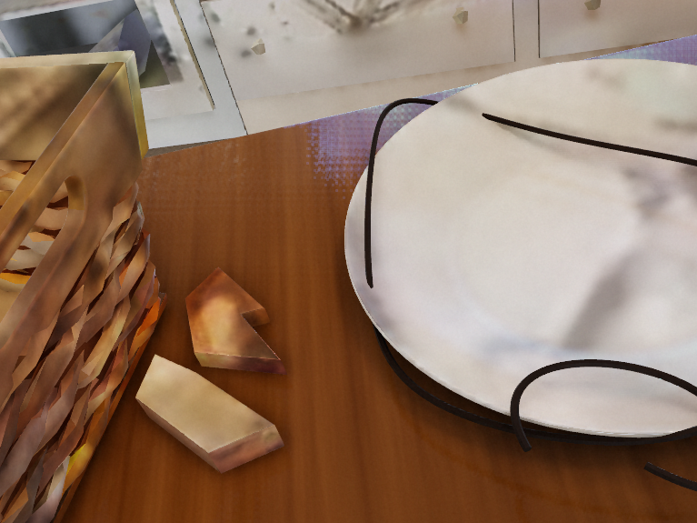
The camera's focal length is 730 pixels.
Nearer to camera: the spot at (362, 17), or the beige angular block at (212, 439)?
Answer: the beige angular block at (212, 439)
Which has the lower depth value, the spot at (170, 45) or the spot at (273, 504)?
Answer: the spot at (273, 504)
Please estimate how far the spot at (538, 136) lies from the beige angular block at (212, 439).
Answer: 22.7 cm
